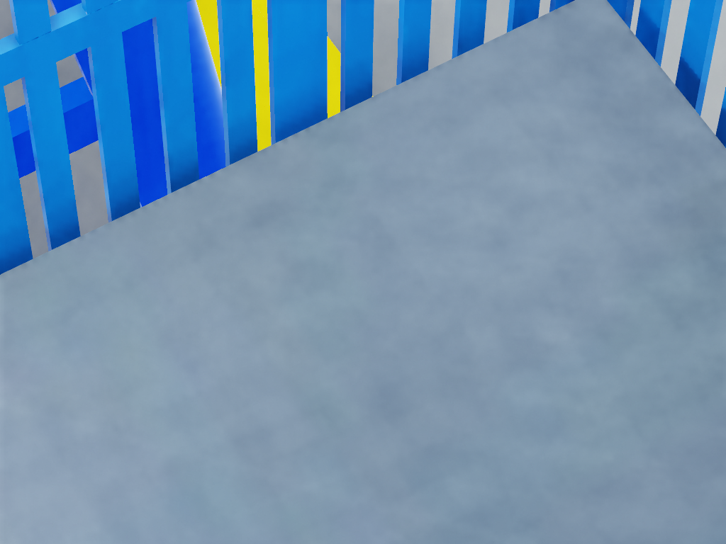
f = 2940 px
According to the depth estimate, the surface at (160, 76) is 89 centimetres from the camera.
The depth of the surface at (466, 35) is 97 centimetres.
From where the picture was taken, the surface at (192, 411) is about 85 centimetres away.
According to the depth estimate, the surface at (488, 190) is 89 centimetres from the camera.
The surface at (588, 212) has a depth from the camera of 88 centimetres.
